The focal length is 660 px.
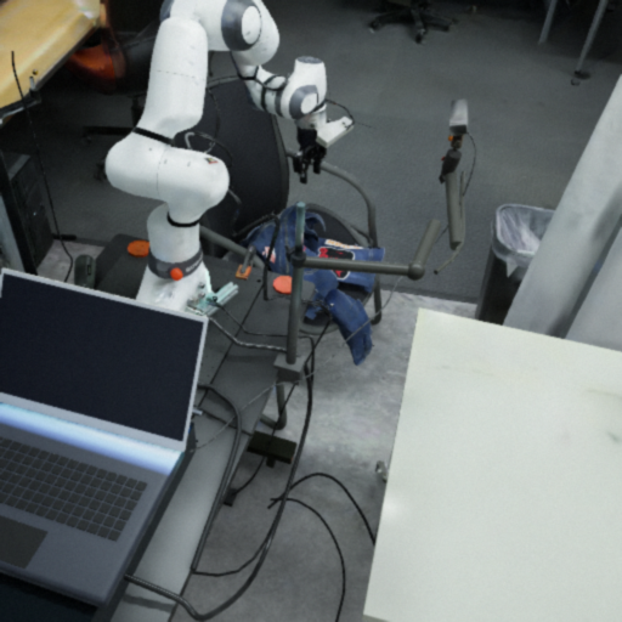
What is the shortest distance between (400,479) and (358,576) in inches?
29.36

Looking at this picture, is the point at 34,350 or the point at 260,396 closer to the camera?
the point at 34,350

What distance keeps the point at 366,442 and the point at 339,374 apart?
30.7 centimetres

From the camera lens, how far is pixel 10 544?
3.461ft

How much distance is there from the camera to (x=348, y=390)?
241.3 cm

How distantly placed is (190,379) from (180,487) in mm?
253

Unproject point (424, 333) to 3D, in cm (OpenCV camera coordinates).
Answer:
(28.0, 5.5, 162.1)

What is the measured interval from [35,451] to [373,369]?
150.4cm

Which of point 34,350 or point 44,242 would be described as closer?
point 34,350

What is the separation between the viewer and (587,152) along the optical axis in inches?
68.41

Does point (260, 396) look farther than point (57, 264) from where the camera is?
No

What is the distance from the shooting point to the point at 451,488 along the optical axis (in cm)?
132.2

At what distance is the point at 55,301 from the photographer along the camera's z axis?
1188mm

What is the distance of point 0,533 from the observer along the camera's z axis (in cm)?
106.6

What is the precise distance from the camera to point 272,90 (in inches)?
66.02

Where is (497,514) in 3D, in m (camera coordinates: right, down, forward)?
(0.366, 0.399, 1.290)

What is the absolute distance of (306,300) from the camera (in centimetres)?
164.2
